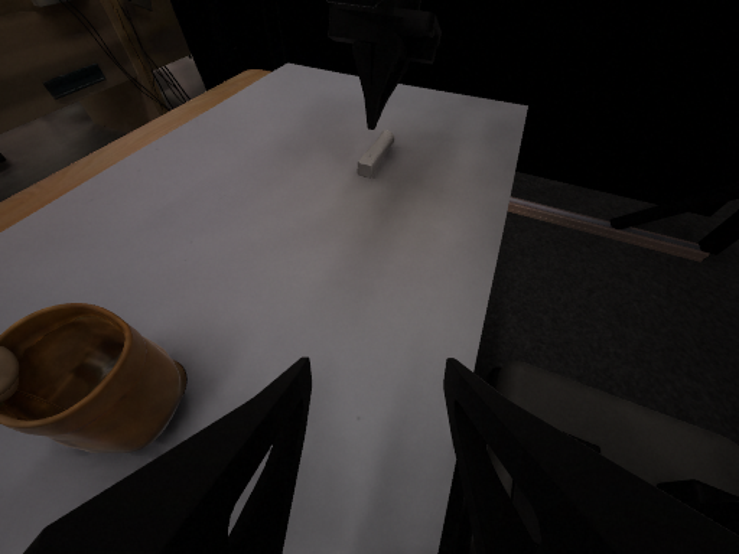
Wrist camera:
Prompt: Let me check the distance from the white tube at (373, 162) to the brown container at (75, 400). I need it in cm. Reply in plain English.
Response: Straight-line distance, the white tube at (373, 162) to the brown container at (75, 400): 35.6 centimeters.

Prompt: I want to know how far pixel (703, 170) is from the camera. I need it in cm. Use a full sentence.
Response: The camera sees pixel (703, 170) at a depth of 120.9 centimeters.

Prompt: What distance is the brown container at (75, 400) from the camera at? I need it in cm. Use a full sentence.
Response: The camera sees the brown container at (75, 400) at a depth of 20.8 centimeters.

Prompt: distance camera the white tube at (373, 162)
I need it in cm. Use a full sentence.
Response: The range from the camera to the white tube at (373, 162) is 38.5 centimeters.

Prompt: Do you think pixel (62, 283) or pixel (250, 423) is closer to the camera? Use a full sentence.
Response: Depth-wise, of pixel (62, 283) and pixel (250, 423), the nearer is pixel (250, 423).

Prompt: How far does pixel (588, 303) lie from the point of view of this shot? I need it in cm. Use a full sentence.
Response: From where the picture was taken, pixel (588, 303) is about 103.0 centimeters away.

Prompt: Could you estimate how far pixel (508, 26) is from the camera? I need it in cm. Use a full sentence.
Response: Measured from the camera, pixel (508, 26) is 110.7 centimeters away.

